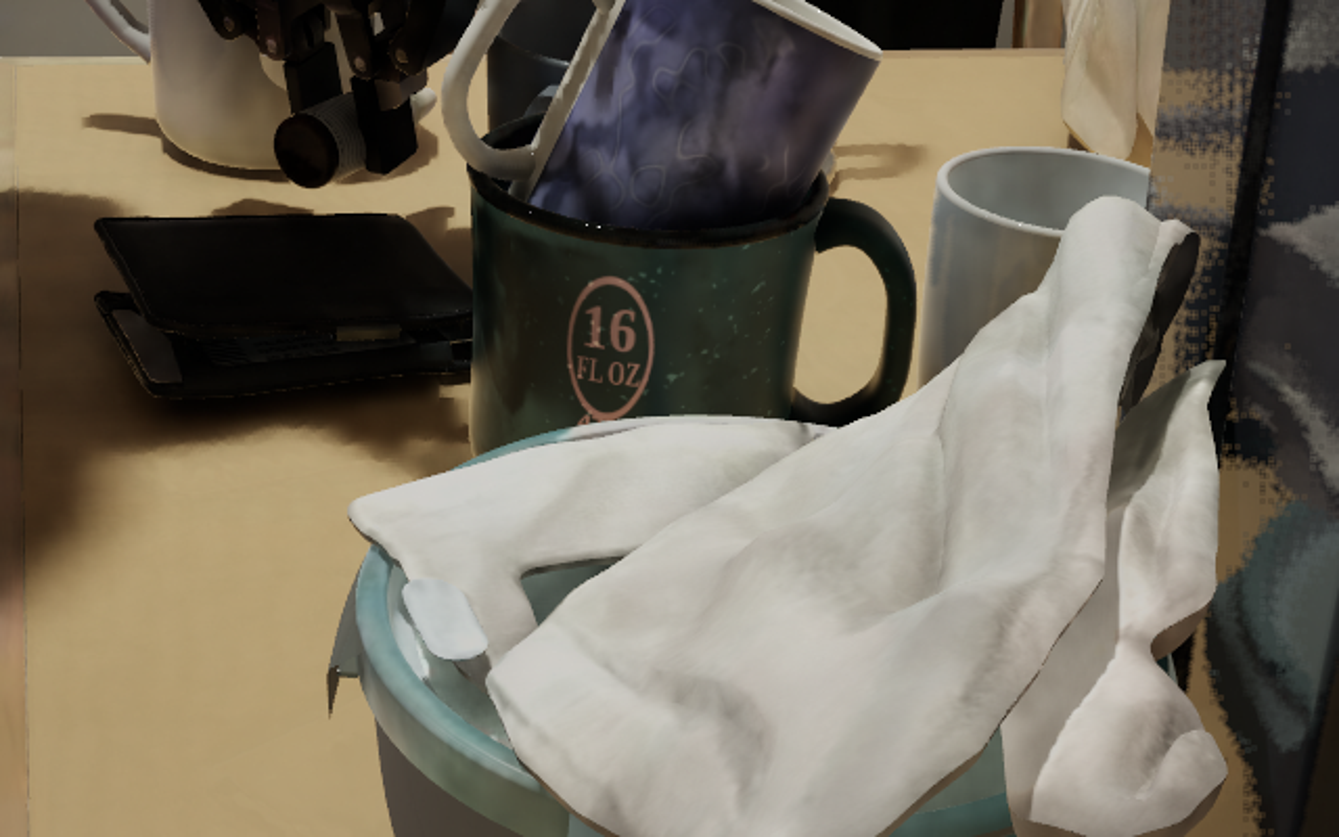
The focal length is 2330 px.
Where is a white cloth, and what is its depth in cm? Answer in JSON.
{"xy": [829, 649], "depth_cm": 37.8}
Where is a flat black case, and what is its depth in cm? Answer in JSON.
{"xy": [390, 260], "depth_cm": 75.4}
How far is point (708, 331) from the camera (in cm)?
63.4
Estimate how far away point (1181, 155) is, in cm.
50.9
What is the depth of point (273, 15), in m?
0.789
